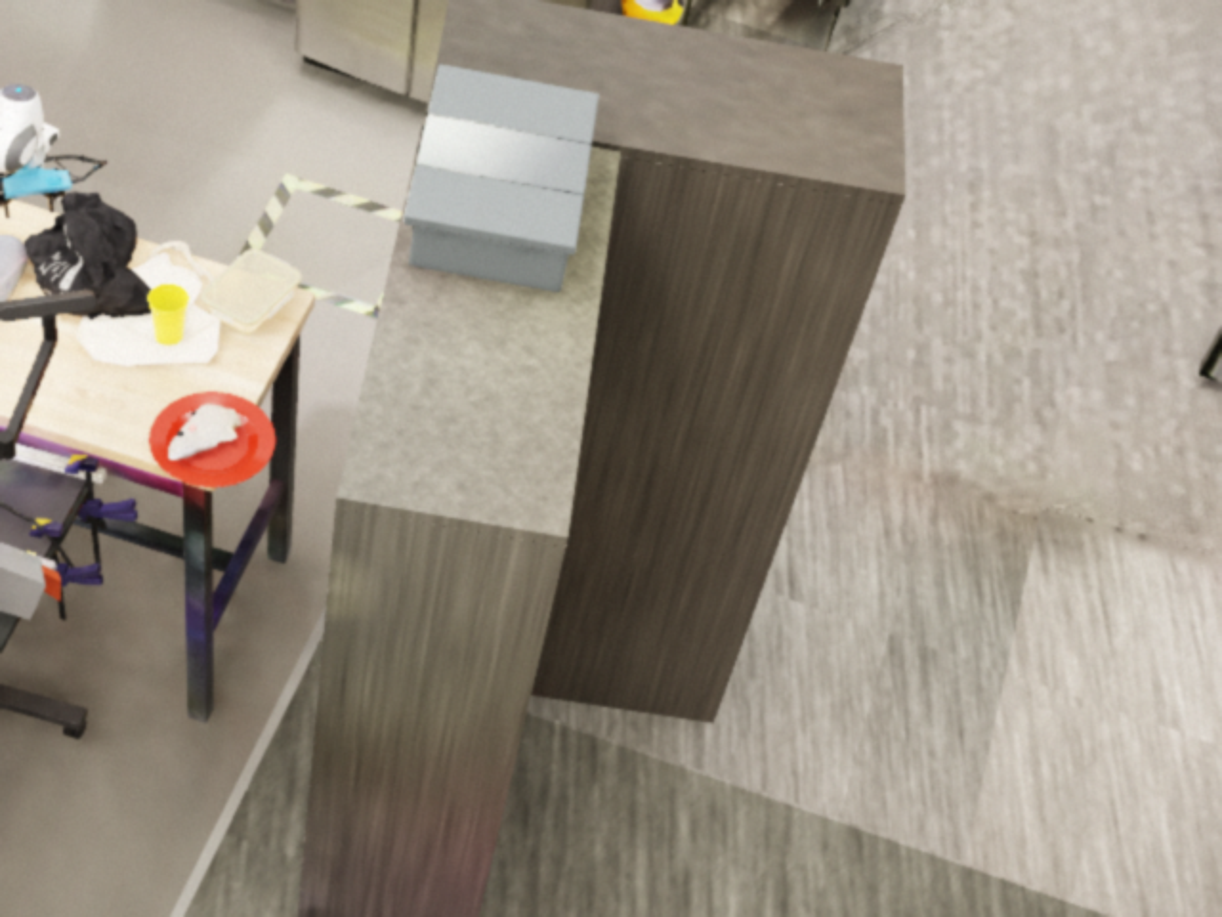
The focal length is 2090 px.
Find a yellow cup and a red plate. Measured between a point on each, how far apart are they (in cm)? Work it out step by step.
Yellow cup: pixel (174, 302), depth ≈ 456.3 cm
Red plate: pixel (230, 459), depth ≈ 441.4 cm
Offset in the image plane ≈ 37.2 cm
Depth offset = 456.3 − 441.4 = 14.9 cm
Straight-line distance = √(offset in the image plane² + depth offset²) = √(37.2² + 14.9²) = 40.1 cm
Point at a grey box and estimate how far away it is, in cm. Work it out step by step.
Location: (484, 201)
Opposite edges: (416, 163), (584, 194)
Apparent size = √((584 − 416)² + (194 − 163)²) = 171 px
Real size ≈ 29.4 cm
Depth = focal length × real size / apparent size = 2090 × 29.4 / 171 = 359.3 cm
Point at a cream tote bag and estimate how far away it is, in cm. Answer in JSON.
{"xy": [126, 344], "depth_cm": 456.2}
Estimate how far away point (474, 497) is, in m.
3.322
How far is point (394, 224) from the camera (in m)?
6.332
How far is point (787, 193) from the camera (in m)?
3.969
